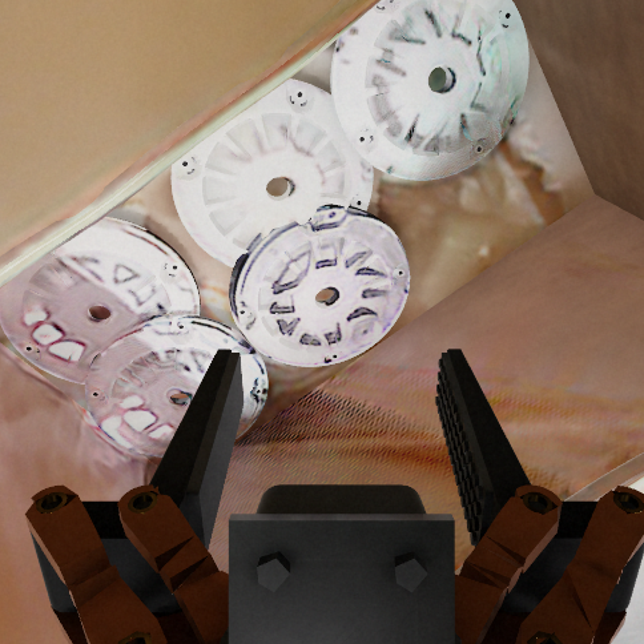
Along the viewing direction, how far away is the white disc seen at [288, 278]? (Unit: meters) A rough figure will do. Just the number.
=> 0.43
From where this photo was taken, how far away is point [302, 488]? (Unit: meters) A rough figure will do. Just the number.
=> 0.09
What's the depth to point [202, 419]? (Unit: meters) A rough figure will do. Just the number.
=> 0.16
